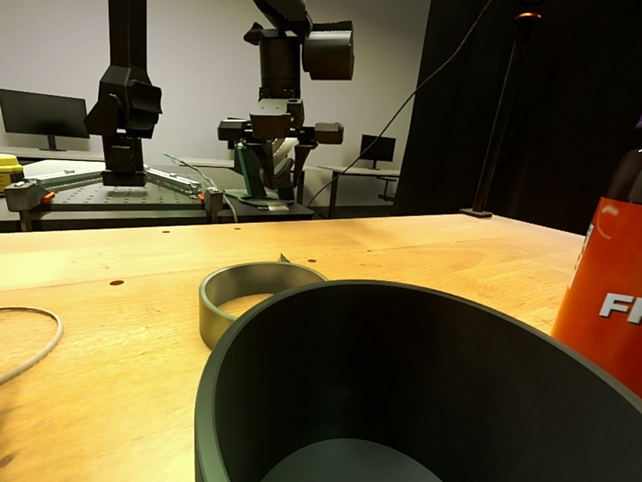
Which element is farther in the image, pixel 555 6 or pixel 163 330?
pixel 555 6

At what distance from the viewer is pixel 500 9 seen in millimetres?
647

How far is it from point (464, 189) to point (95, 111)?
2.504 feet

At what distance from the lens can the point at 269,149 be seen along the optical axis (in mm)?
486

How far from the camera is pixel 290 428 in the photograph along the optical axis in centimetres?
9.9

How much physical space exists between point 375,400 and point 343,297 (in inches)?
1.70

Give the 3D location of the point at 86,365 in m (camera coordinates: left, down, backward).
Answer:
(0.109, 0.058, -0.138)

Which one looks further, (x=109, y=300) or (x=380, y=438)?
(x=109, y=300)

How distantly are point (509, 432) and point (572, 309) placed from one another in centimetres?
7.5

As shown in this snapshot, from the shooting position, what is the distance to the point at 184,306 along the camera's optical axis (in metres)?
0.19

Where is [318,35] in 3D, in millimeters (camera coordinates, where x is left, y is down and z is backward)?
(3, -264, -389)

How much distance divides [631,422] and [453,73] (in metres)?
0.85

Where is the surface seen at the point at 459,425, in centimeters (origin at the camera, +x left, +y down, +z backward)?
(-4.2, 5.6, -9.3)

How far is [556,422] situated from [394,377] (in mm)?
44

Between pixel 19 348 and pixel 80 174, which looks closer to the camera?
pixel 19 348

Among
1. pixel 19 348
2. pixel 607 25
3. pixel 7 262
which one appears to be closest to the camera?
pixel 19 348

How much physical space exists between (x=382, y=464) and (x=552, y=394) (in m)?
0.06

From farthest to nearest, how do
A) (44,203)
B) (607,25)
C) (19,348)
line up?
(607,25)
(44,203)
(19,348)

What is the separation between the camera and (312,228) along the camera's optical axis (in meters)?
0.41

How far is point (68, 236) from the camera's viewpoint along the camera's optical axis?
0.967ft

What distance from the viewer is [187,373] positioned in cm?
13.9

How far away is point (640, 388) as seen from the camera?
10.4cm

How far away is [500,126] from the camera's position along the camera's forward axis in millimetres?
572
